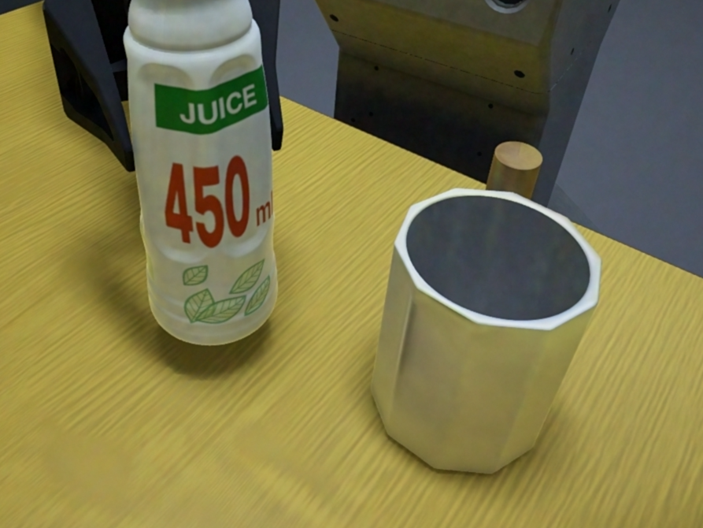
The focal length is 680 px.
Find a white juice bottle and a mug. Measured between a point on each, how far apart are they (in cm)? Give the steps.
White juice bottle: at (216, 259), depth ≈ 30.1 cm
Mug: at (461, 335), depth ≈ 26.0 cm
Difference across the image ≈ 10.0 cm
Depth difference = 30.1 - 26.0 = 4.1 cm
Straight-line distance = sqrt(difference across the image^2 + depth difference^2) = sqrt(10.0^2 + 4.1^2) = 10.8 cm
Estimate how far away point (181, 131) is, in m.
0.263
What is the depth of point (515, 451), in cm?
31.0
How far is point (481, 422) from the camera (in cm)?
28.8
